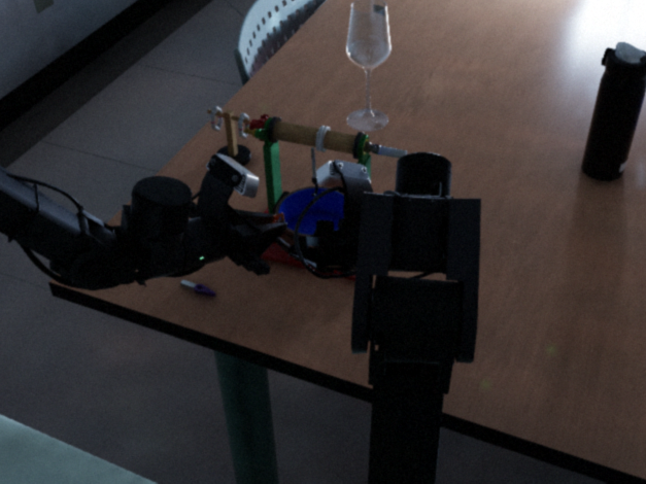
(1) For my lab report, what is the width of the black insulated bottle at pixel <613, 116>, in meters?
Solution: 0.07
